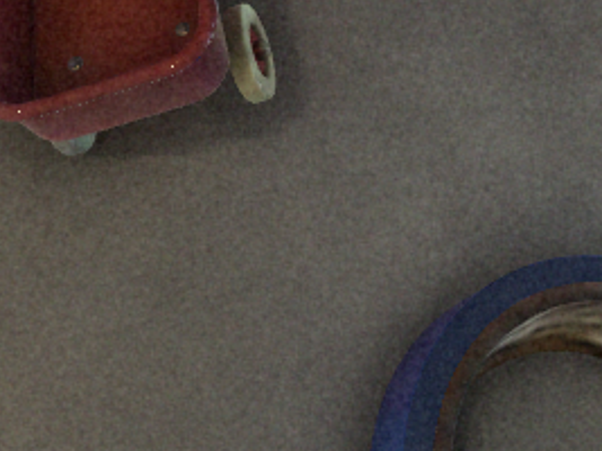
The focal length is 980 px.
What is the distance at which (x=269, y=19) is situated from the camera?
0.243 m

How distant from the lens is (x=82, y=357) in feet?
0.691

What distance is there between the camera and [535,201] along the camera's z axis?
24.4 cm

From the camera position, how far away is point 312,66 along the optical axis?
0.242m

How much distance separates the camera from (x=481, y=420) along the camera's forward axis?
8.85 inches

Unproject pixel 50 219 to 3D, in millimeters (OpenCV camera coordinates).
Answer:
(-56, -1, 217)

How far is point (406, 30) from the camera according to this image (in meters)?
0.250

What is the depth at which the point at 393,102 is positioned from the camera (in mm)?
244

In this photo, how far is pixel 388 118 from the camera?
0.794 feet

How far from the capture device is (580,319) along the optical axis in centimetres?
22.2
